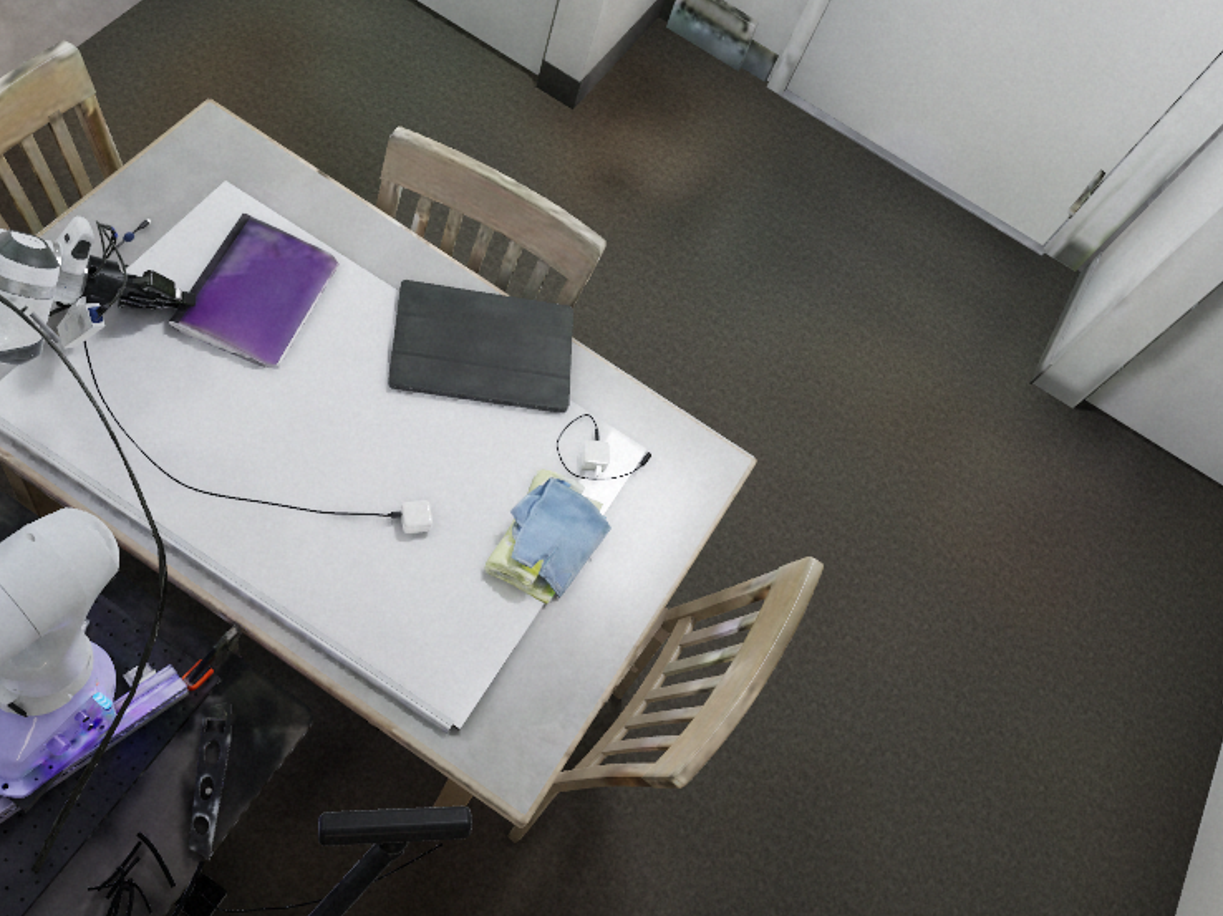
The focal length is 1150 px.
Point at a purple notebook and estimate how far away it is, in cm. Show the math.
Pixel: (275, 290)
Opposite edges: (207, 264), (304, 321)
Span in pixels = √((304 - 207)² + (321 - 264)²) = 113 px
True span ≈ 18.8 cm
Distance from the camera = focal length × true span / span in pixels = 1150 × 18.8 / 113 = 191.3 cm
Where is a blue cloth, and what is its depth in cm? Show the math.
Pixel: (579, 532)
Opposite edges: (519, 501), (587, 559)
Span in pixels = √((587 - 519)² + (559 - 501)²) = 89 px
True span ≈ 14.5 cm
Distance from the camera = focal length × true span / span in pixels = 1150 × 14.5 / 89 = 187.4 cm
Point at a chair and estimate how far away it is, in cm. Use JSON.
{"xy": [781, 587], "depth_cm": 182.6}
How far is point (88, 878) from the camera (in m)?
1.52
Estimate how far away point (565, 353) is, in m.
2.02
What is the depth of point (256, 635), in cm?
169.3
